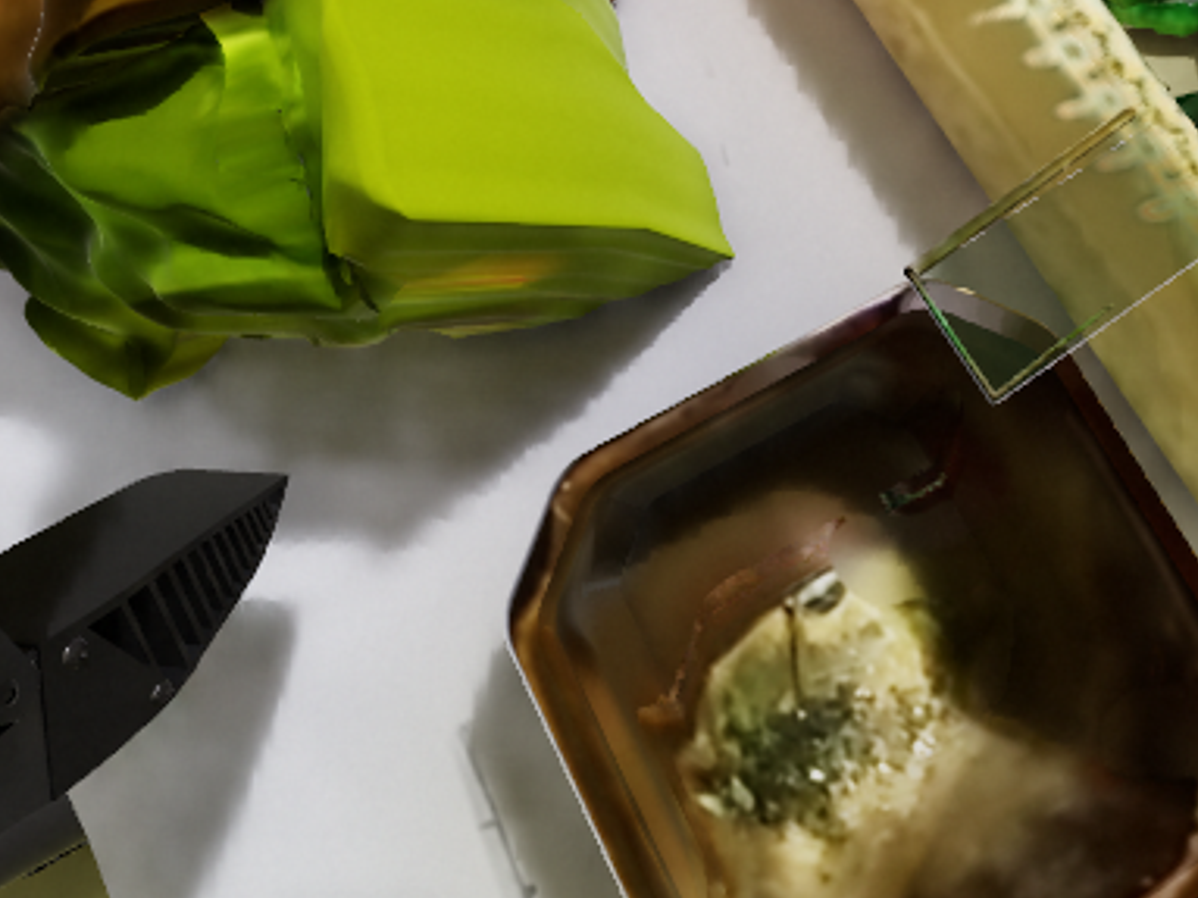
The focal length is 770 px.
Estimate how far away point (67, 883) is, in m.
0.733
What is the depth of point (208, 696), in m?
0.205
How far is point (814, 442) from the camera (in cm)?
20.2
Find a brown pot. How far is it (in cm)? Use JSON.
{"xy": [914, 833], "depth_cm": 17.6}
